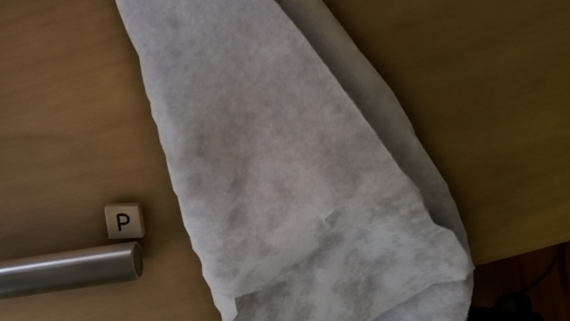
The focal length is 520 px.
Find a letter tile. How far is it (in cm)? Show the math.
Pixel: (121, 214)
Opposite edges: (106, 221), (143, 219)
Size in the image = √((143 - 106)² + (221 - 219)²) = 37 px
True size ≈ 2.0 cm
Depth = focal length × true size / size in the image = 520 × 2.0 / 37 = 28.1 cm
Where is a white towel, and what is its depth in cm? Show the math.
Pixel: (279, 198)
Opposite edges: (170, 177), (395, 96)
Size in the image = √((395 - 170)² + (177 - 96)²) = 239 px
True size ≈ 11.7 cm
Depth = focal length × true size / size in the image = 520 × 11.7 / 239 = 25.5 cm
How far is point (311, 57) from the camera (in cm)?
23.9
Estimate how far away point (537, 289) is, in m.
1.141
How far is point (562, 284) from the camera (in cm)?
113.9
